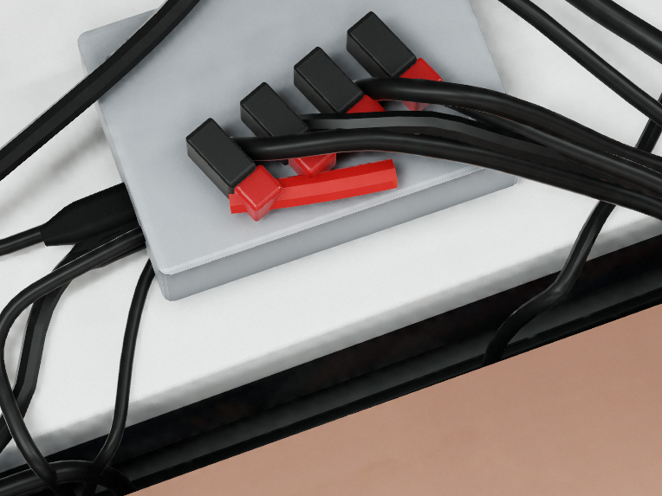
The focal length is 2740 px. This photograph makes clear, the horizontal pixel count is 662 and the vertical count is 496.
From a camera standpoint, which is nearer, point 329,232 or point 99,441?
point 329,232

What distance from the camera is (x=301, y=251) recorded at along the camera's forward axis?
64.0cm

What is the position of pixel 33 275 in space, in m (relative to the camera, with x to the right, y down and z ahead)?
(-0.070, 0.007, 0.644)

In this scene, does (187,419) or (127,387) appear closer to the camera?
(127,387)

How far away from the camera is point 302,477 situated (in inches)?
24.61

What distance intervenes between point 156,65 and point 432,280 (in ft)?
0.269

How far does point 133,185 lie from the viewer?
625 millimetres

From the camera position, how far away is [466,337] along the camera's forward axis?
0.745 meters

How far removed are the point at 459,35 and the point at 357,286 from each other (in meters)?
0.063

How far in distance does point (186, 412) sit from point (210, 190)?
3.93 inches

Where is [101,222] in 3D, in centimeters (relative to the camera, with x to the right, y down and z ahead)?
(-5.3, -0.6, 63.6)

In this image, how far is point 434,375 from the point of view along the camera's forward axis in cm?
73.3

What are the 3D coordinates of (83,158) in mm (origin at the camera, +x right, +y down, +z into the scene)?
(-59, -21, 652)

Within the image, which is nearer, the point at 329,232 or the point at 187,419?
the point at 329,232

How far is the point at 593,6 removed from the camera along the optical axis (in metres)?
0.653

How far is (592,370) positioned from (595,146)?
2.04 inches

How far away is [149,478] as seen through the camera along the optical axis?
2.374ft

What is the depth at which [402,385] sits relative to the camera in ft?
2.404

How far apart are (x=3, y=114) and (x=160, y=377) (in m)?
0.075

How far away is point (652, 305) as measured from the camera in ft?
2.394

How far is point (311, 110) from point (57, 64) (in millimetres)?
68
